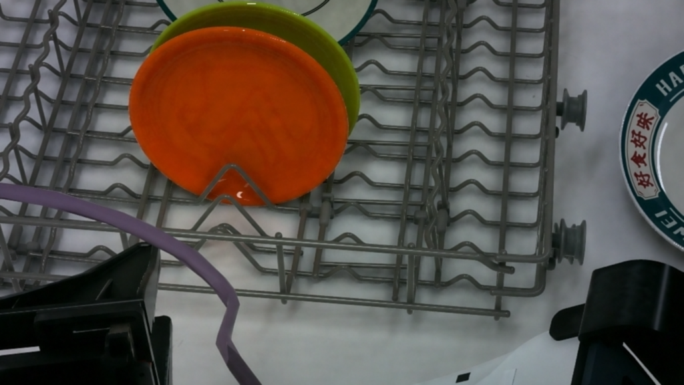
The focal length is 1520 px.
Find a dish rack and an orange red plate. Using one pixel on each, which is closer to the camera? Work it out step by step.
Dish rack: at (558, 240), depth ≈ 96.0 cm
Orange red plate: at (272, 122), depth ≈ 106.1 cm
Depths: 96.0 < 106.1
Closer: dish rack
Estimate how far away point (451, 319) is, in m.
1.02
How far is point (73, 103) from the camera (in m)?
1.16
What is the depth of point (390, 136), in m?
1.14
